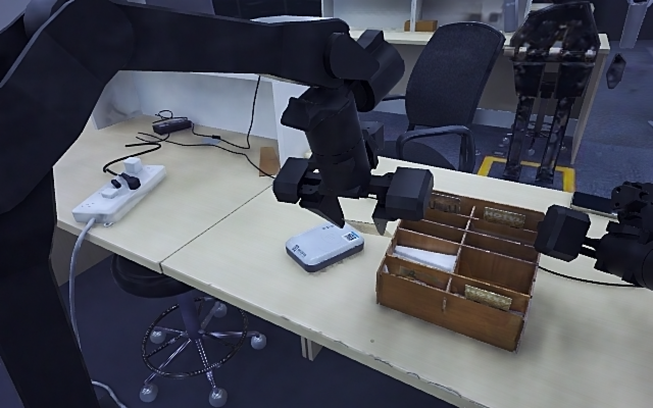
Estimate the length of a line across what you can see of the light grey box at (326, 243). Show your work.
Physical size ≈ 12.6 cm
Edge pixels: (292, 259), (355, 231)
Size in pixels = √((355 - 292)² + (259 - 231)²) = 69 px
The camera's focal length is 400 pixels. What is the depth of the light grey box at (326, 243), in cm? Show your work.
Depth = focal length × physical size / size in pixels = 400 × 12.6 / 69 = 73.0 cm
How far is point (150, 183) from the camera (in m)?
0.953
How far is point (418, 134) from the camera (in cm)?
137.2
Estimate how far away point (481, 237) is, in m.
0.577
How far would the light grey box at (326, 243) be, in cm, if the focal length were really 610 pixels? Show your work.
Depth = focal length × physical size / size in pixels = 610 × 12.6 / 69 = 111.4 cm
